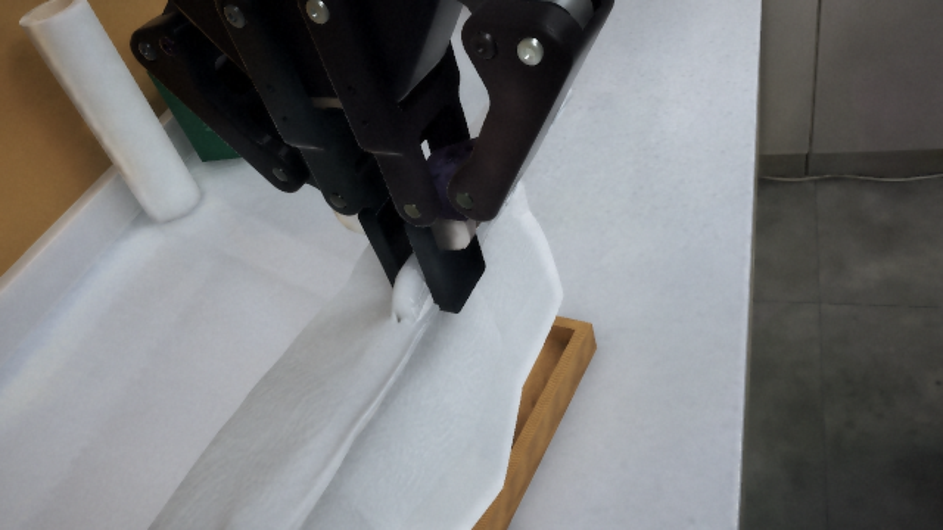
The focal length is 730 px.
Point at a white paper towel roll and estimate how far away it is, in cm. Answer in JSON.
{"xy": [106, 96], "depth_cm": 65.3}
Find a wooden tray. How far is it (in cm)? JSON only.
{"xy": [559, 384], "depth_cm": 43.8}
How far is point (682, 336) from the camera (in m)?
0.47
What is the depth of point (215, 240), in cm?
69.4
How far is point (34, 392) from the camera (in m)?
0.60
